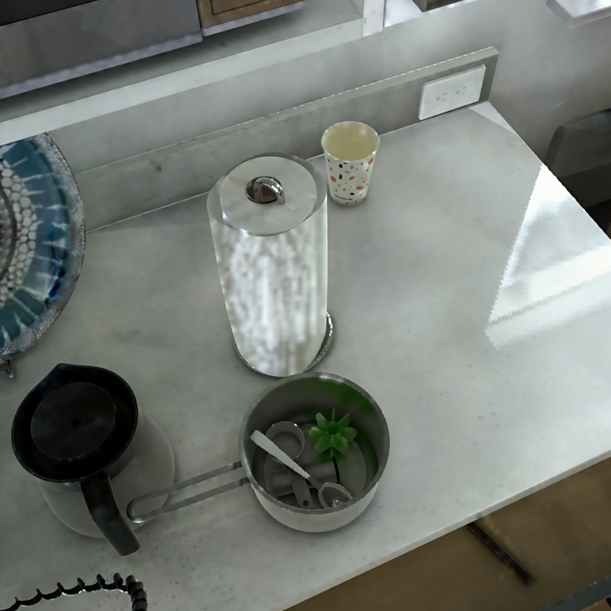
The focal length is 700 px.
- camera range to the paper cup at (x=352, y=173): 1060 mm.
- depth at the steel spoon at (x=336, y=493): 861 mm.
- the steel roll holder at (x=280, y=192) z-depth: 743 mm.
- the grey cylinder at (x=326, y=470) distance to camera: 854 mm.
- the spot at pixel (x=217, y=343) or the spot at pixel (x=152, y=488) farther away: The spot at pixel (x=217, y=343).
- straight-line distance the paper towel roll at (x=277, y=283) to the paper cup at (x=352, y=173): 329 mm.
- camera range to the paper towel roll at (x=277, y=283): 801 mm.
